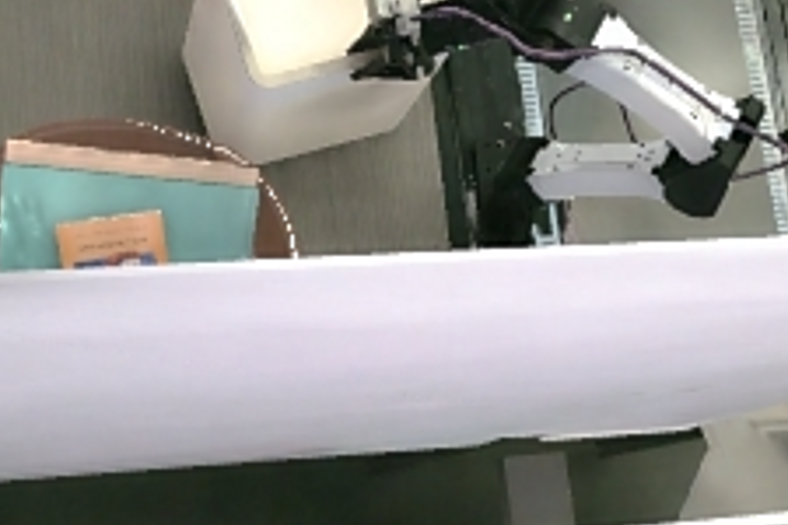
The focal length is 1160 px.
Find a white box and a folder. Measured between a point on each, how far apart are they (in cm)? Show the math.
White box: at (285, 96), depth ≈ 136.6 cm
Folder: at (204, 169), depth ≈ 142.7 cm
Offset across the image ≈ 12.5 cm
Depth offset = 142.7 − 136.6 = 6.1 cm
Straight-line distance = √(offset across the image² + depth offset²) = √(12.5² + 6.1²) = 13.9 cm
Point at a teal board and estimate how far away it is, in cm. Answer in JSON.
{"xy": [201, 232], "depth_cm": 143.4}
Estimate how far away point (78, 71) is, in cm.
157.0
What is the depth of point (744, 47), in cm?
178.0
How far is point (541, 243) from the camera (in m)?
1.65
